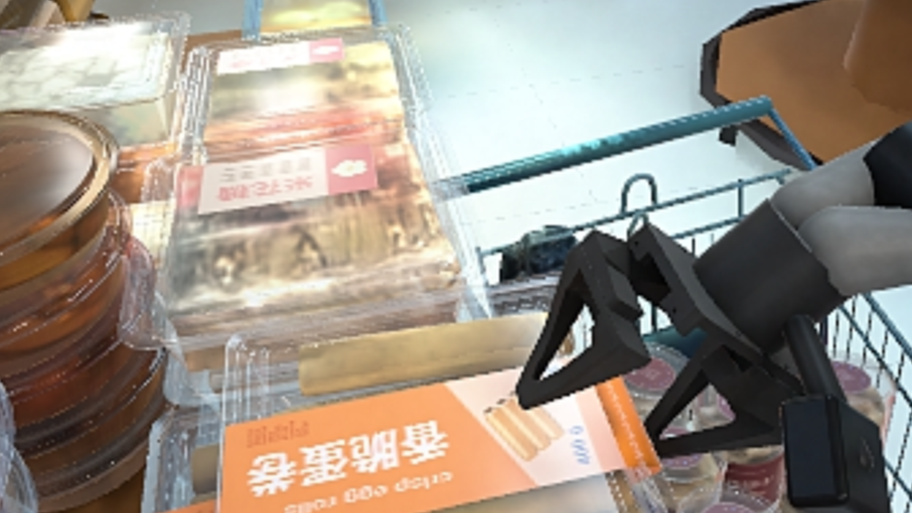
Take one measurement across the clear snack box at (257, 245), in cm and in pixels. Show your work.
Real size: about 24.0 cm
Opposite edges: (122, 295), (460, 171)
Apparent size = sqrt((460 - 122)^2 + (295 - 171)^2) = 360 px
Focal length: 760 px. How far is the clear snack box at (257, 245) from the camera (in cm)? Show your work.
Depth = focal length * real size / apparent size = 760 * 24.0 / 360 = 50.7 cm
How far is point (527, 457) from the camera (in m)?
0.373
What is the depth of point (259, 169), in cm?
56.4
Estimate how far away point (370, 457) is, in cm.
37.6
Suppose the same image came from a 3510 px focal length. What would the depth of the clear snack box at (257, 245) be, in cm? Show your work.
Depth = focal length * real size / apparent size = 3510 * 24.0 / 360 = 234.0 cm
